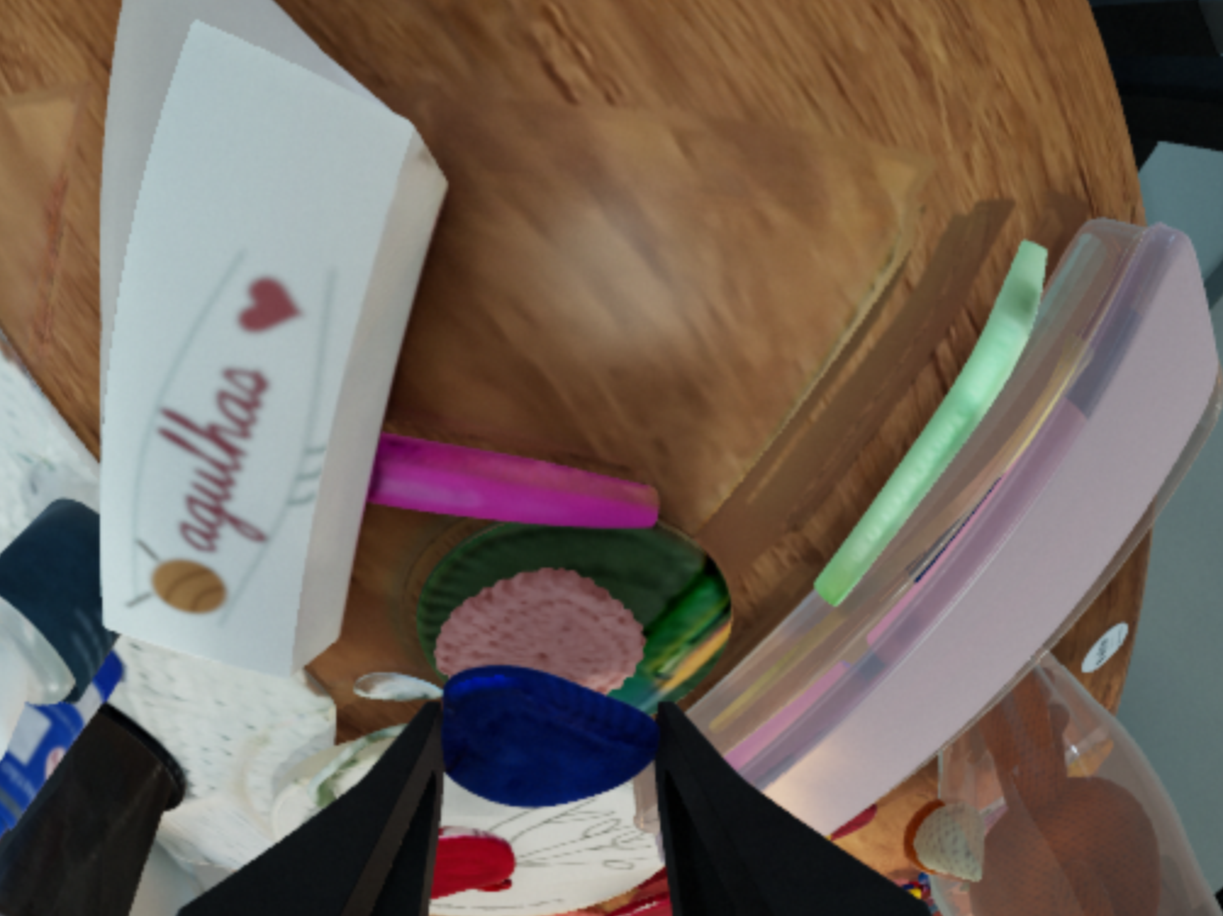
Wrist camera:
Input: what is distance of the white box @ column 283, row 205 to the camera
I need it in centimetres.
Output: 8 cm
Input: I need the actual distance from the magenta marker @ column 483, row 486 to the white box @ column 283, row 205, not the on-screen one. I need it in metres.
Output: 0.07 m
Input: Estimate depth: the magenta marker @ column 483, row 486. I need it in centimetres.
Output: 12 cm
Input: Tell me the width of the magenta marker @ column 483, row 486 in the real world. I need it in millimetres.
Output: 14 mm
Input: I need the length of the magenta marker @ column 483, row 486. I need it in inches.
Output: 2 in
